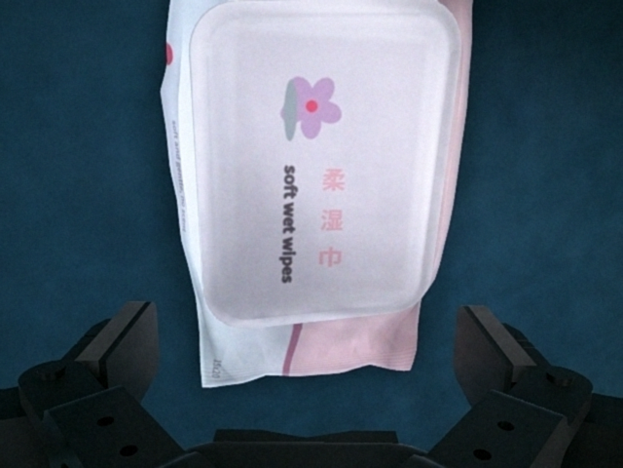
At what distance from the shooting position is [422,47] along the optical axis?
14.2 centimetres

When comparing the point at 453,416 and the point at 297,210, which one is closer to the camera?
the point at 297,210

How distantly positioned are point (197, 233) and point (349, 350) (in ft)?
0.24

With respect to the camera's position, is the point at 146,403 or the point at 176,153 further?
the point at 146,403

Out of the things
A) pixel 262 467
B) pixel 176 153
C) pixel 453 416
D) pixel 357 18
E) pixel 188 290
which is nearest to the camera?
pixel 262 467

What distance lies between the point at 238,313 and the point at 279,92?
2.52 inches

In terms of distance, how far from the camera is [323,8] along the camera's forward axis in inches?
5.33

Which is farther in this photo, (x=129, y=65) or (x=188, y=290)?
(x=188, y=290)

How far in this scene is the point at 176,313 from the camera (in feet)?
0.68

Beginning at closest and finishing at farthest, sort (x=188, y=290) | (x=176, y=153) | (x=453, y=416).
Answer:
1. (x=176, y=153)
2. (x=188, y=290)
3. (x=453, y=416)

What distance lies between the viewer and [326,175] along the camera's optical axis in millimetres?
147

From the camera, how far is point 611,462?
99mm

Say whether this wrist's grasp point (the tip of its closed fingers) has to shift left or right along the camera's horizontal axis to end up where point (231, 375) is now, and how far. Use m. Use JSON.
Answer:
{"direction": "left", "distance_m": 0.029}

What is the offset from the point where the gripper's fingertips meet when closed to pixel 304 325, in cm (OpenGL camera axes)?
(-0.1, -0.2, -1.5)

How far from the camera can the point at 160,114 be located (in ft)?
0.61

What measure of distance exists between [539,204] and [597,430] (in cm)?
14.3

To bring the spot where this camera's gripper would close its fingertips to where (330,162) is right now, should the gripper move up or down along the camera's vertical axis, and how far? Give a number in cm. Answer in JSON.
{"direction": "up", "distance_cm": 4.7}

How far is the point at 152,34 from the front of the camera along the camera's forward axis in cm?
17.7

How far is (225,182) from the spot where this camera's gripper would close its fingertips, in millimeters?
49

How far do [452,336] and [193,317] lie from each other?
0.12 m

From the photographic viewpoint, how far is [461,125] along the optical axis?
0.629ft

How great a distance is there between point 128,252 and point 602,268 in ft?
0.68

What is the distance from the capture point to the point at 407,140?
0.15 m

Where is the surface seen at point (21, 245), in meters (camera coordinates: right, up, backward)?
(-0.104, -0.004, -0.189)

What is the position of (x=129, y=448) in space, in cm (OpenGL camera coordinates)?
(-2.6, -3.1, -7.6)

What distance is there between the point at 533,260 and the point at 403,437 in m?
0.10

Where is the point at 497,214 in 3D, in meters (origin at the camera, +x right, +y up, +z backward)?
(0.079, 0.008, -0.223)
